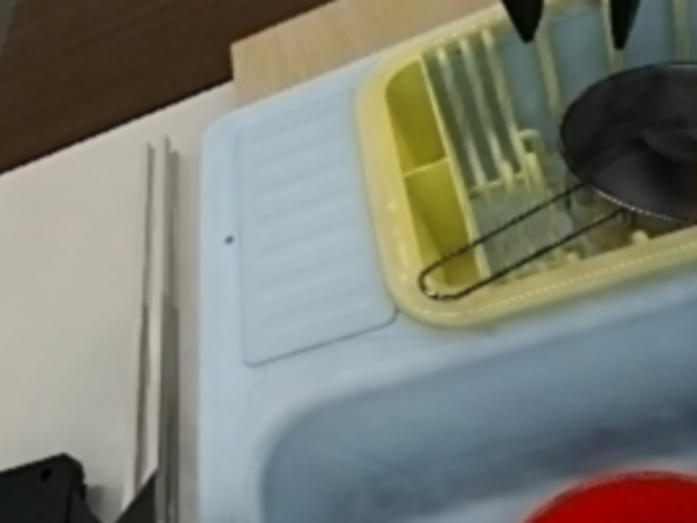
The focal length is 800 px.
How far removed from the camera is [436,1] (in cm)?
53.0

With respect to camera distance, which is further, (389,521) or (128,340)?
(128,340)

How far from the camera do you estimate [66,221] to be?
0.545 meters

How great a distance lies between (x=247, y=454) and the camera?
0.804 feet

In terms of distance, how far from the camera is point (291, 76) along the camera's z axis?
535mm

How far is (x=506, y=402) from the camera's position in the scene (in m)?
0.260

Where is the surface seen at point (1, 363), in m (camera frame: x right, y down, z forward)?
(-0.211, 0.063, 0.474)

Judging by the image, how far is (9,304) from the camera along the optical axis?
50.9 cm

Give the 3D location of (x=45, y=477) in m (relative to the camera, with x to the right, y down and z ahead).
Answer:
(-0.146, 0.104, 0.372)

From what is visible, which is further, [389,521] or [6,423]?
[6,423]

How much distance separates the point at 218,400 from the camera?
264 mm

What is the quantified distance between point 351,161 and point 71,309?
0.818 feet

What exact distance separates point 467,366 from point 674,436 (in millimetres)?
80

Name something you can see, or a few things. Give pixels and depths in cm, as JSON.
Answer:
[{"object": "yellow dish rack", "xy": [423, 185], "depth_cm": 29.8}]

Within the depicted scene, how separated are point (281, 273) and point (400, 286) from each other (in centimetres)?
5.0

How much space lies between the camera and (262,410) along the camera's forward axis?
0.833 feet

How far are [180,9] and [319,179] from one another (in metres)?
0.467
